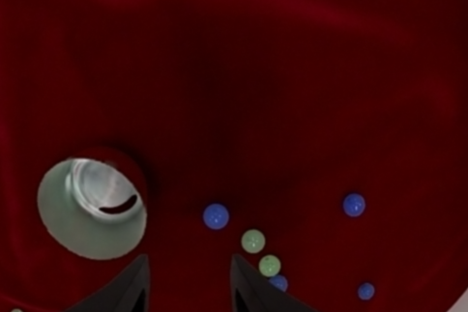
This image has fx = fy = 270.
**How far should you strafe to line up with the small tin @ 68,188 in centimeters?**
6.7cm left

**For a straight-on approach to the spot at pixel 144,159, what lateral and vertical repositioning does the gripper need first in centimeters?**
2.3cm left, then 3.3cm up

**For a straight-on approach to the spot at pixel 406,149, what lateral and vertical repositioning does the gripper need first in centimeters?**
13.8cm right, then 4.1cm up

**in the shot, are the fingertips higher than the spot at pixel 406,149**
no

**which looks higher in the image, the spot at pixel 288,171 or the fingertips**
the spot at pixel 288,171

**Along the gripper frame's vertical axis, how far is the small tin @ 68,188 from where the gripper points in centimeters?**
2.0cm up

